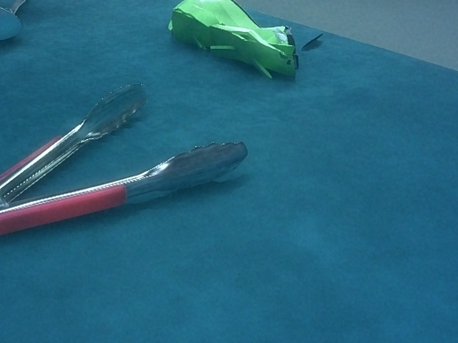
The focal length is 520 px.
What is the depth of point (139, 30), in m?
0.678
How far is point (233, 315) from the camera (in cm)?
30.4
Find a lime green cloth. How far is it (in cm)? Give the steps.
Location: (208, 17)
Edge pixels: (174, 7), (298, 58)
Span in the image = √((298 - 174)² + (58 - 7)²) = 134 px
Physical span ≈ 16.2 cm
Depth = focal length · physical span / span in the image = 520 · 16.2 / 134 = 62.9 cm
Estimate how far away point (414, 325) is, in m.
0.301
